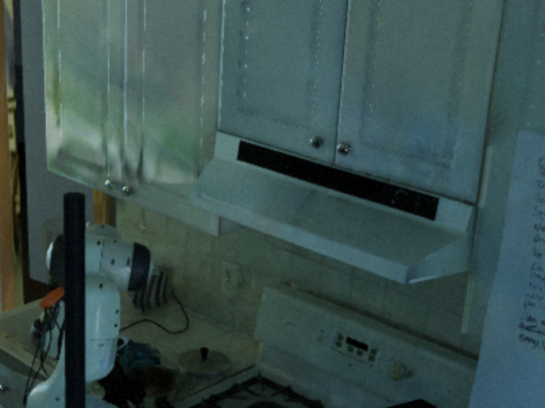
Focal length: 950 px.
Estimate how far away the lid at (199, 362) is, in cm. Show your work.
Real size ≈ 15.8 cm
Edge pixels: (177, 362), (230, 362)
Size in the image = 230 - 177 = 53 px
Depth = focal length × real size / size in the image = 950 × 15.8 / 53 = 283.2 cm
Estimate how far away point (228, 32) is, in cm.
235.8
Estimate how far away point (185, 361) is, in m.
2.812
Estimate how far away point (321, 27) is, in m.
2.160
